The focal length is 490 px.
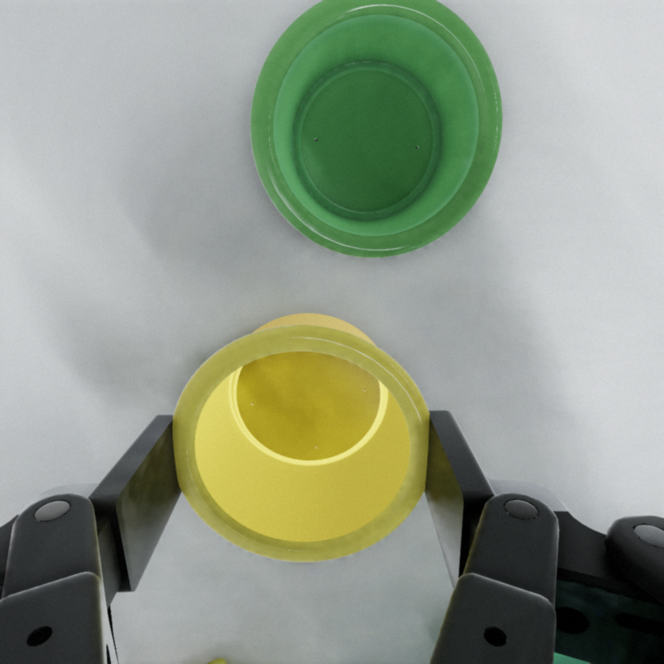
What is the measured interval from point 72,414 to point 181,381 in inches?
1.57

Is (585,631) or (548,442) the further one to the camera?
(548,442)

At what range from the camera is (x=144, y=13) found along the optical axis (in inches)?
5.16

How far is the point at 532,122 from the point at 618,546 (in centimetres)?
11.4

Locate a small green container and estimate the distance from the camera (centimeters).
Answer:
[356, 85], 13.0 centimeters

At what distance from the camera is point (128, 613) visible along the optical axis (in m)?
0.189

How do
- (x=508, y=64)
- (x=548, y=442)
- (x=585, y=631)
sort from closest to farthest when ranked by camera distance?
(x=585, y=631)
(x=508, y=64)
(x=548, y=442)

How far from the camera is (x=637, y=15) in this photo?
0.430 feet

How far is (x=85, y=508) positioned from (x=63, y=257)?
96 mm

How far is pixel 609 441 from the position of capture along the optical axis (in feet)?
0.550

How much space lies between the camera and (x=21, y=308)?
6.08 inches

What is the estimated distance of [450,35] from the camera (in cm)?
10.0

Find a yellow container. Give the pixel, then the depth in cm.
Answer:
[226, 482], 13.5 cm

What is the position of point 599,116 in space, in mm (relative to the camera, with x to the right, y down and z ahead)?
(76, -61, 138)

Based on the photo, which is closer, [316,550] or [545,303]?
[316,550]

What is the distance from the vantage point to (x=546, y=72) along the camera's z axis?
0.443 feet

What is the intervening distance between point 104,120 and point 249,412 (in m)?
0.096

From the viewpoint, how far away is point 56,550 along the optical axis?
71 millimetres

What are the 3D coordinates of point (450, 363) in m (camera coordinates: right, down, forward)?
(0.039, 0.010, 0.160)
